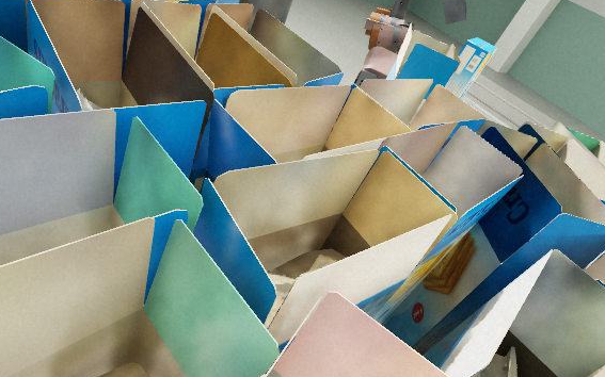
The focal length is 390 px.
1. Relative to the camera, is the open cracker box at pixel (279, 46) farther off than pixel (50, 280)?
Yes.
2. Say the depth of pixel (286, 116). A rough figure will do. Tell me briefly.
About 25 cm.
3. How much distance separates the camera from pixel (566, 329)? A rough figure will do. Tell me briefly.
21 cm.
4. Work out how far pixel (72, 182) is from the camera's viewpoint. A rough figure will do. Tell me briefly.
About 17 cm.
5. As seen in the photo, which lies farther from the camera: pixel (110, 105) or pixel (26, 141)? Answer in a sentence.
That's pixel (110, 105).
6. Using depth, how far is the open cracker box at pixel (279, 46) from pixel (110, 105)? A rough figure will do. Tell me briefly.
~14 cm
7. Checking: how far is pixel (347, 129) from my camera right now? A rough figure will do. Tell me briefly.
29 cm from the camera.
8. Checking: how far is pixel (566, 329) from pixel (50, 280)? A rough figure will do. Tell me briefly.
About 24 cm.
